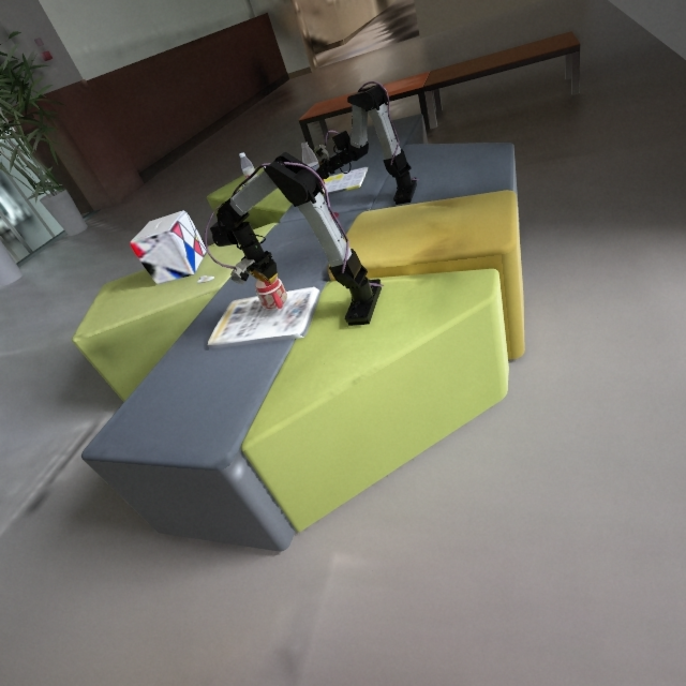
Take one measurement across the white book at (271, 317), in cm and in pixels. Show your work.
True size ≈ 34.4 cm
Edge pixels: (215, 327), (314, 310)
Size in the image = √((314 − 215)² + (327 − 310)²) = 100 px
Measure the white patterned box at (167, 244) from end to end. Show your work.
True size ≈ 29.6 cm
Edge pixels: (153, 219), (185, 276)
Size in the image = √((185 − 153)² + (276 − 219)²) = 65 px
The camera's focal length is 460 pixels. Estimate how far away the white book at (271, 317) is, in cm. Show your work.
Depth = focal length × true size / size in the image = 460 × 34.4 / 100 = 158.2 cm
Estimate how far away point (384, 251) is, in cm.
153.2
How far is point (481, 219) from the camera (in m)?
1.504
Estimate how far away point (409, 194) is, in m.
1.872
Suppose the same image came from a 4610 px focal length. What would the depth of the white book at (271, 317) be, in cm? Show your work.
Depth = focal length × true size / size in the image = 4610 × 34.4 / 100 = 1585.8 cm
